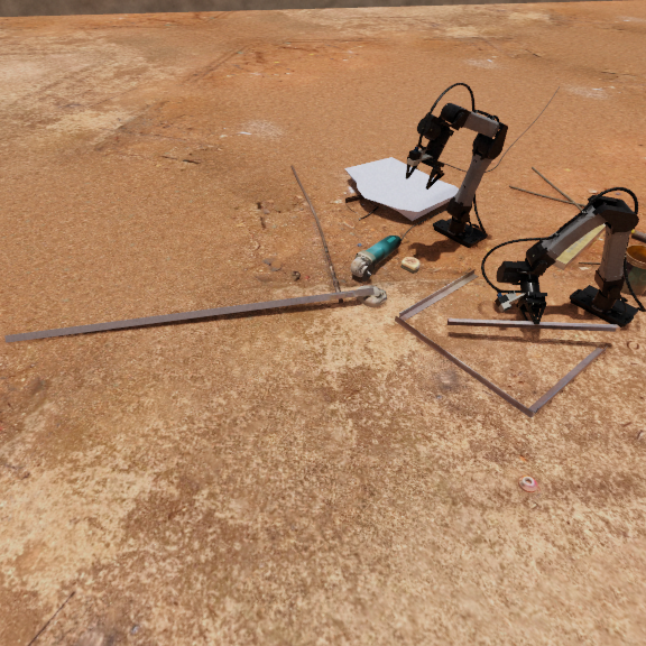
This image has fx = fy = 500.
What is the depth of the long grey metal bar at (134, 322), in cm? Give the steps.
True size: about 124.6 cm
Edge pixels: (5, 339), (373, 291)
Apparent size = sqrt((373 - 5)^2 + (339 - 291)^2) = 371 px
Distance from the camera = focal length * true size / apparent size = 500 * 124.6 / 371 = 167.9 cm
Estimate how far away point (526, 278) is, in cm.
166.1
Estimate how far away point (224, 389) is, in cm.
150.3
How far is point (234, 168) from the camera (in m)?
2.599
